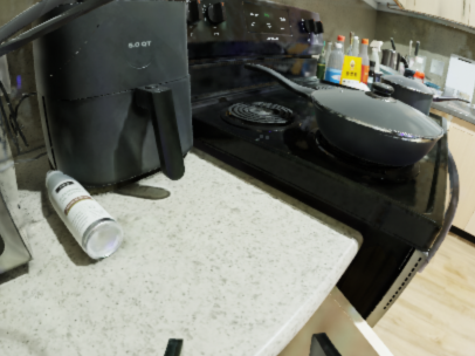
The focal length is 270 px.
- Should the hand be moved left or right to match up with the black pan at (390, 153)? Reply in plain English.
- Right!
- From the wrist cam's point of view, where is the fryer basket at (146, 135) relative to the gripper's aim, horizontally and vertically? Round it. Reply in plain English.
- The offset is 13 centimetres to the left and 17 centimetres up.
- How far is it from the fingertips to the white oil spray can at (89, 227)? Round it. Reply in plain English.
- 21 centimetres from the fingertips.
- Which one's closer to my fingers, point (312, 158) or point (87, 221)? Reply in plain English.
- Closest is point (87, 221).
- Compared with the jaws, is point (272, 283) on the left or the right? Reply in plain English.
- right
- how much further forward from the fingertips to the fryer basket at (146, 135)
Round it. Reply in plain English.
- Approximately 27 centimetres.
- Tell me whether the black pan at (390, 153) is above or below the gripper axis in the wrist view, and how far. Round it. Reply in plain English.
- I'd say 13 centimetres up.
- By how much should the gripper move forward to bring its tips level with the black pan at (390, 153)? Round it. Reply in plain English.
- 22 centimetres.
